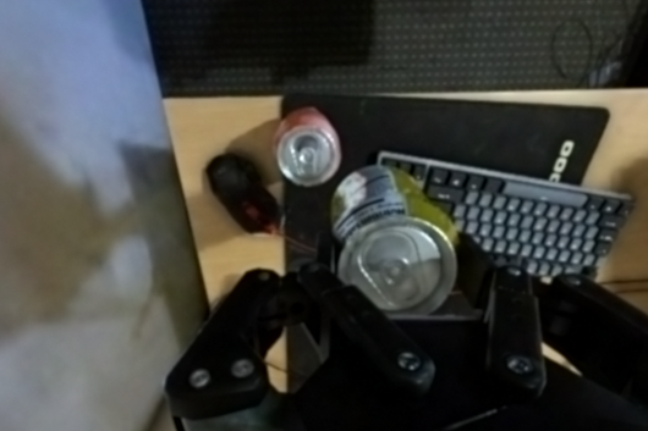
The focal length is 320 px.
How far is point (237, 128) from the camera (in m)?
0.401
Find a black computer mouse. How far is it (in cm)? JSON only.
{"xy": [246, 186], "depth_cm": 40.0}
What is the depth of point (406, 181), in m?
0.182
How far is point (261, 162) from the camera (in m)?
0.421
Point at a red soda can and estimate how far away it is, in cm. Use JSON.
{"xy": [302, 144], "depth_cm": 30.4}
